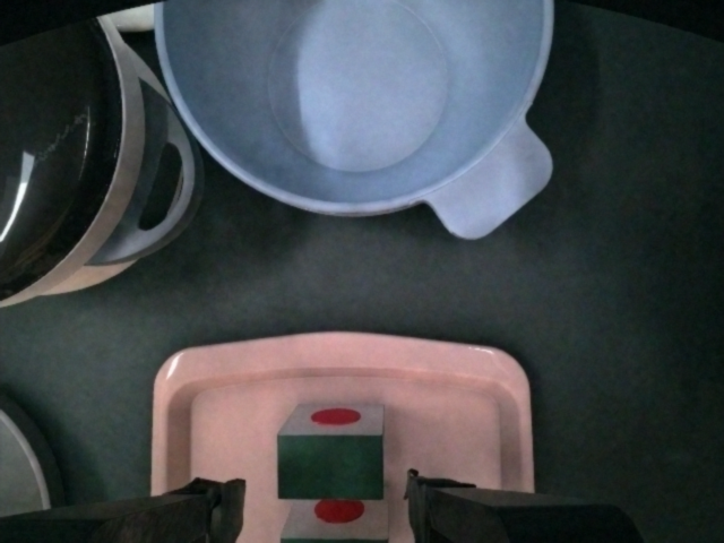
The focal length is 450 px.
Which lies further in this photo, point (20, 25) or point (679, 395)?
point (679, 395)

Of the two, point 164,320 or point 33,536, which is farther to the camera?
point 164,320

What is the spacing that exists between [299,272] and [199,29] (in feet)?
0.313

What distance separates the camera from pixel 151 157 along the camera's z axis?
5.54 inches

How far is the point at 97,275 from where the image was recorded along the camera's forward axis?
0.540 feet

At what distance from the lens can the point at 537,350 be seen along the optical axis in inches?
7.22

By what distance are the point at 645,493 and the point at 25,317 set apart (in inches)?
10.57

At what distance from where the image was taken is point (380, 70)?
0.183 meters

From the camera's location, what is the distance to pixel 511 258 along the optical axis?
184 mm

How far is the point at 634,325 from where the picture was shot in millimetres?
182

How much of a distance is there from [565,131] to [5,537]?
0.203 m

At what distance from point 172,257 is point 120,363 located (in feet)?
0.165

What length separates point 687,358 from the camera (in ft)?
0.594

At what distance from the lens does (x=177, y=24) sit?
0.473ft

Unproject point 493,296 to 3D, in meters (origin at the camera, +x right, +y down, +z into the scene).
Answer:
(0.054, 0.010, 0.184)

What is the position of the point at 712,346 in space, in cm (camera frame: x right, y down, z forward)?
(14.1, 3.0, 18.1)

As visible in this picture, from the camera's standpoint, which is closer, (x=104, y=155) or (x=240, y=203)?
(x=104, y=155)
